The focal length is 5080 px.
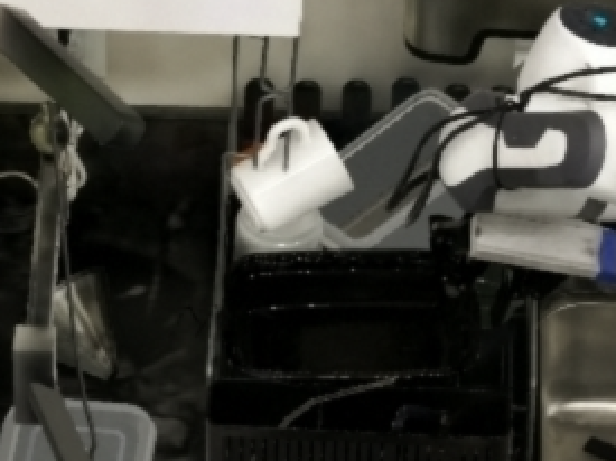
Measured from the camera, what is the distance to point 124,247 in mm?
4746

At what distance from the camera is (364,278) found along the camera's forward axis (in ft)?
14.703

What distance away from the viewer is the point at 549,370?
4.742m

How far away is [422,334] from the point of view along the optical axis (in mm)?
4468

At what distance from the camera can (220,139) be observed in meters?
4.742

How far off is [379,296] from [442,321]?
0.060 metres

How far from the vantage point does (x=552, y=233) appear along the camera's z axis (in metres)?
4.246

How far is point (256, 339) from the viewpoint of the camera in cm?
446.5

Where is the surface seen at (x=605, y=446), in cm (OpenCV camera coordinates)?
(27.8, 20.2, 475.4)

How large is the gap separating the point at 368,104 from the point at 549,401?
0.337m

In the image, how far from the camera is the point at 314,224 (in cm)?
453.5

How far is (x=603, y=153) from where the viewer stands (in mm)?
3949

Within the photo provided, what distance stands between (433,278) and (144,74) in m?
0.397

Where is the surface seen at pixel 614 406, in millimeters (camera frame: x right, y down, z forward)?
(288, 165, 4785)

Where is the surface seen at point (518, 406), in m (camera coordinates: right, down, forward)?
(0.189, 0.158, 4.568)
